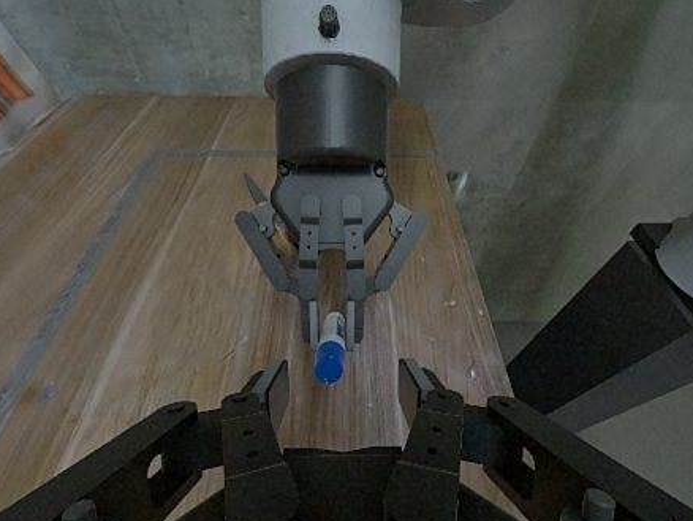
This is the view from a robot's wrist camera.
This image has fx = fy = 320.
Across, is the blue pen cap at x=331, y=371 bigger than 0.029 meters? No
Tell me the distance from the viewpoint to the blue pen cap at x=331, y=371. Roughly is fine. It's 0.18 meters away.
